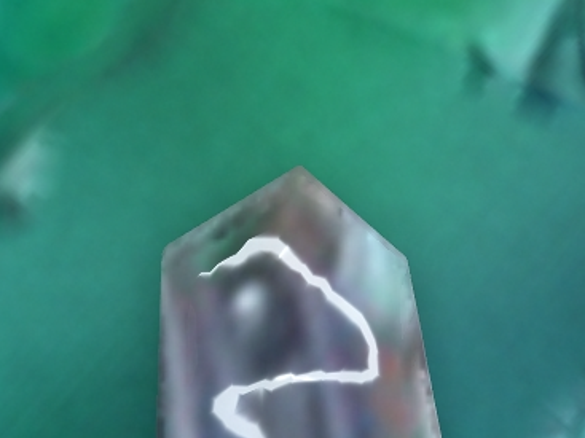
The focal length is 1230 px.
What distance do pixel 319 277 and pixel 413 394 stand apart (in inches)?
0.54

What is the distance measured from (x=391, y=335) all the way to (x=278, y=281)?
0.038ft

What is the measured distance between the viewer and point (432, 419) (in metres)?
0.111

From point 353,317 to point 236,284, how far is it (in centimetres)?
1.1

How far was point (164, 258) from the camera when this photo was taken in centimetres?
11.6

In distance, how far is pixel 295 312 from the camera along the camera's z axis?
4.45 inches

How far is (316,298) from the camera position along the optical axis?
113mm

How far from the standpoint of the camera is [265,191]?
11.6cm

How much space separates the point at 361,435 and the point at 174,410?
0.68 inches

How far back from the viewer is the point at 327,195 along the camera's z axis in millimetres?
116

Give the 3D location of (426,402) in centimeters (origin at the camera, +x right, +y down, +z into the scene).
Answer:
(1.2, 1.7, 11.2)

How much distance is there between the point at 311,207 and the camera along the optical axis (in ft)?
0.376

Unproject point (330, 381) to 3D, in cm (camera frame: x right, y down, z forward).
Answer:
(0.3, 1.5, 11.2)

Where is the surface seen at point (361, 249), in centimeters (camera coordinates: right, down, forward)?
(0.6, 0.3, 11.4)

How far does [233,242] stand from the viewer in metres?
0.115

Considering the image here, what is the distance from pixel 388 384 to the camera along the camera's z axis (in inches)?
4.40
